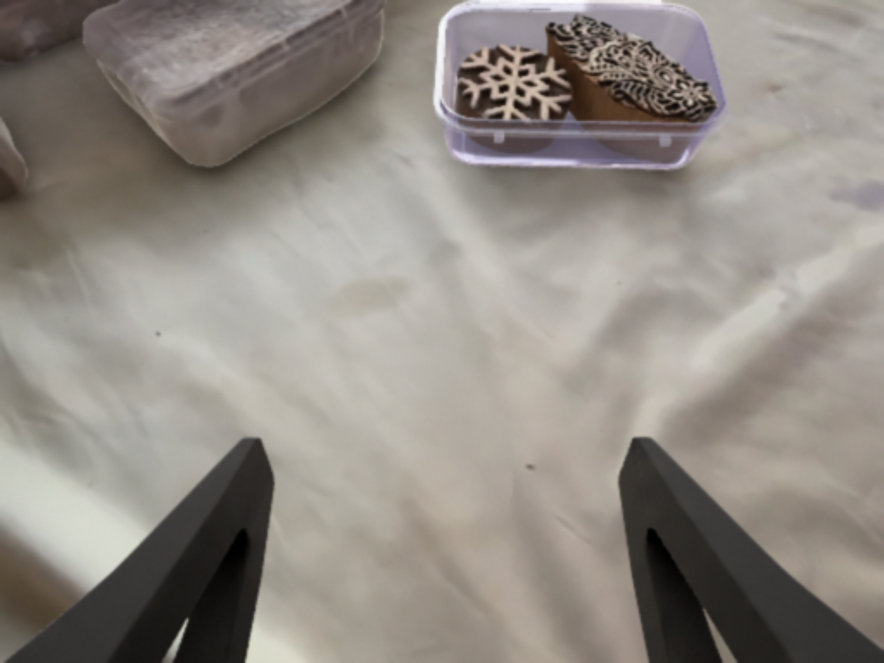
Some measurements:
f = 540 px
what's the side-to-side gap from the fingers to the spot at pixel x=382, y=114
Roughly is fine.
Answer: 3 centimeters left.
Find the left/right offset of the spot at pixel x=47, y=378 relative to the tips of the gripper. Roughly is fine.
Answer: 17 centimeters left.
Is the gripper going to be short of the spot at pixel x=382, y=114 even after moving 60 centimeters in the direction it points?
Answer: No.
Ignoring left-right and up-down, how far ahead of the fingers along the approach axis is the spot at pixel x=57, y=334? Roughly is fine.
Answer: About 12 centimeters.
Looking at the image, is the spot at pixel x=57, y=334 situated on the gripper's left or right?
Answer: Left.
How far ahead, along the approach direction, is the spot at pixel x=47, y=378 from the gripper fingers? Roughly is fine.
Answer: About 10 centimeters.
